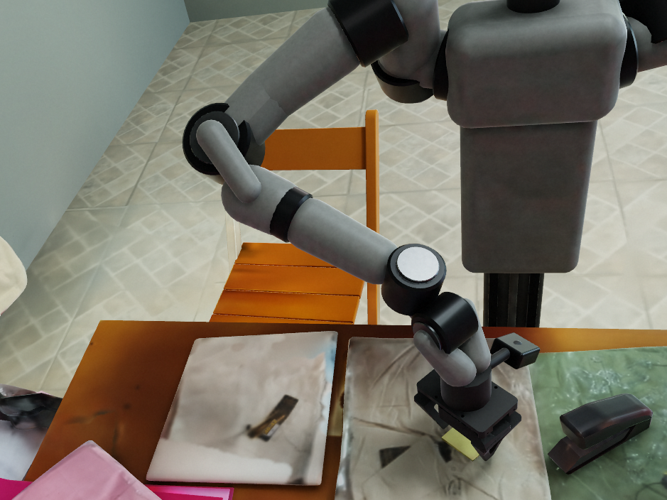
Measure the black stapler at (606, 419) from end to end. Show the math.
Physical size ≈ 13.0 cm
Opposite edges: (547, 455), (640, 400)
Apparent size = √((640 − 547)² + (455 − 400)²) = 108 px
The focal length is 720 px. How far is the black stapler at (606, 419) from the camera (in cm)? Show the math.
Depth = focal length × physical size / apparent size = 720 × 13.0 / 108 = 86.7 cm
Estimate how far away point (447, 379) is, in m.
0.799
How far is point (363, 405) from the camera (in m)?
1.011
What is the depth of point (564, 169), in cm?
95.8
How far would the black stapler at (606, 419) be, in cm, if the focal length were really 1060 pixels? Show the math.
Depth = focal length × physical size / apparent size = 1060 × 13.0 / 108 = 127.6 cm
